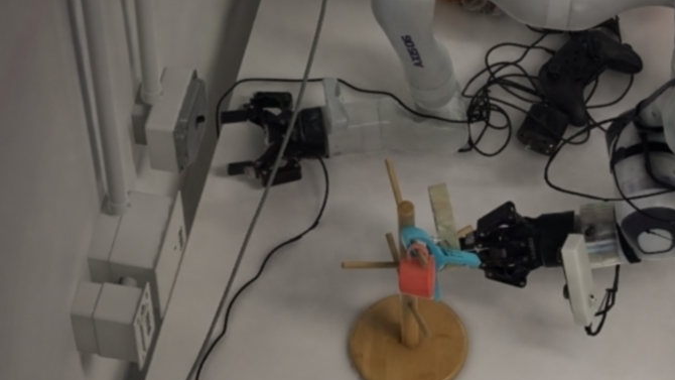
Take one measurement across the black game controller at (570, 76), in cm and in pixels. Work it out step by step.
Actual size ≈ 7.6 cm
Opposite edges: (539, 70), (590, 80)
Size in pixels = √((590 - 539)² + (80 - 70)²) = 52 px
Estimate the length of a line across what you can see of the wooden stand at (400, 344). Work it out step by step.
Actual size ≈ 16.4 cm
Opposite edges: (349, 344), (468, 344)
Size in pixels = 468 - 349 = 119 px
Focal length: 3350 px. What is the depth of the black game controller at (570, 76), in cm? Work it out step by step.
Distance from the camera = focal length × actual size / size in pixels = 3350 × 7.6 / 52 = 489.6 cm
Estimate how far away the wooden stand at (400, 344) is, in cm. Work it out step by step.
Distance from the camera = focal length × actual size / size in pixels = 3350 × 16.4 / 119 = 461.7 cm
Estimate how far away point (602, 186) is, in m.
4.789
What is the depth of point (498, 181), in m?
4.791
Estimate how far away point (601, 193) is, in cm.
478.3
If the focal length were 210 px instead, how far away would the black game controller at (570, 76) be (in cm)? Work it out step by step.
Distance from the camera = focal length × actual size / size in pixels = 210 × 7.6 / 52 = 30.7 cm
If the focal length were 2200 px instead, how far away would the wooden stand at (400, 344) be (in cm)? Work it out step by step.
Distance from the camera = focal length × actual size / size in pixels = 2200 × 16.4 / 119 = 303.2 cm
